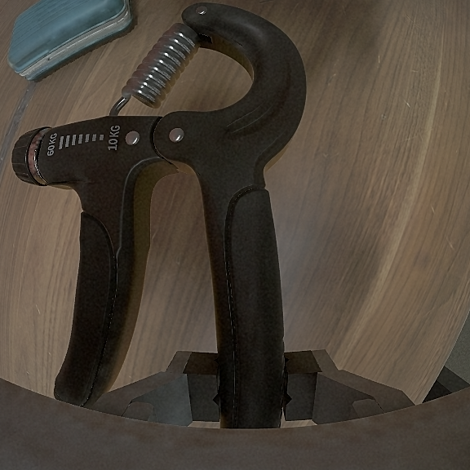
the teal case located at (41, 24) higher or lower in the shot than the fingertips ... Higher.
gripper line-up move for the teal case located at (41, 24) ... 0.17 meters to the left, then 0.22 meters up.
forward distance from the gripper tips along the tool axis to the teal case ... 0.05 meters.
